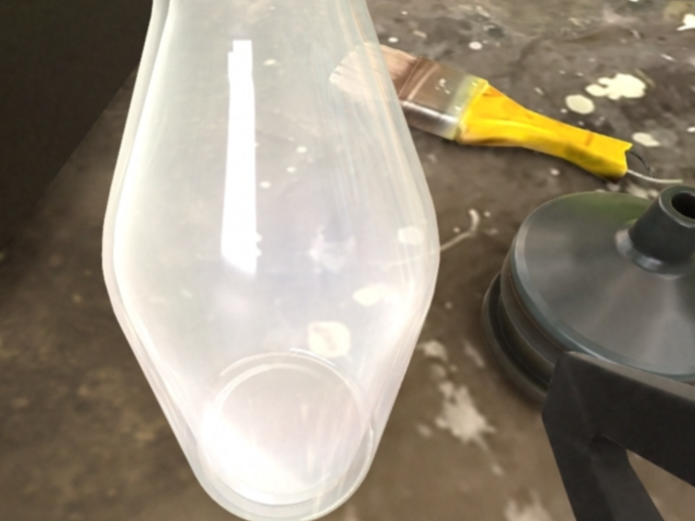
If the gripper moves 500 mm in the direction it points, is it still short of the yellow paint brush at (466,103), or not? (Y/N) Answer: N
how far up or down should you move the gripper, in its own frame, to line up on the yellow paint brush at (466,103) in mm? Answer: 14 up
Shift needed to aim at pixel (565,129), excluding any forward motion in mm? Answer: 153 right and 3 up
Pixel (565,129): still ahead of the fingertips after they advance 140 mm in the direction they face? (Y/N) Answer: Y
Along the line the hand is pointing, how far ahead of the fingertips does pixel (574,214) lie in mm? Leave out the unit. Answer: 113
